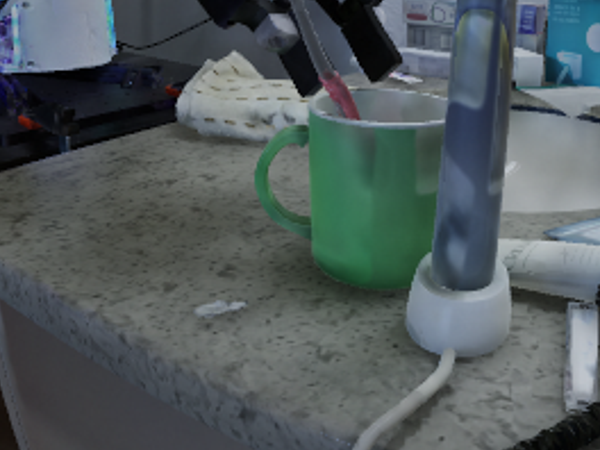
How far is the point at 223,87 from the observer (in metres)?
0.58

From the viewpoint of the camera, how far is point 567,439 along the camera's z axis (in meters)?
0.20

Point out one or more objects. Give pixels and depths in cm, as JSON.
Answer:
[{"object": "white charger cable", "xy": [367, 437], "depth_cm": 20.5}]

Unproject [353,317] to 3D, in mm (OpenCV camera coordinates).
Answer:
(24, 42, 302)

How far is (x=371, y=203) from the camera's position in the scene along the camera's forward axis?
29.9 cm

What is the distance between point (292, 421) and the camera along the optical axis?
238 mm

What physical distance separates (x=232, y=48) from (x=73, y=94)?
2.522 feet

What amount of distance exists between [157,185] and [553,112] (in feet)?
1.75

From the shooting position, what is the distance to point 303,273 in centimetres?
34.0

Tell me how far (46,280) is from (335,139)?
0.536 ft

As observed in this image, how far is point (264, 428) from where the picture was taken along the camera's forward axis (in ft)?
0.82

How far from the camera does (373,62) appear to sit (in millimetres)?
340

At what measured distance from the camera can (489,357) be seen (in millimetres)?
267

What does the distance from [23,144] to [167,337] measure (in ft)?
1.59

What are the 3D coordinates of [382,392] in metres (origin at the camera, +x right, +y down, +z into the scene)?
(0.030, 0.065, 0.250)
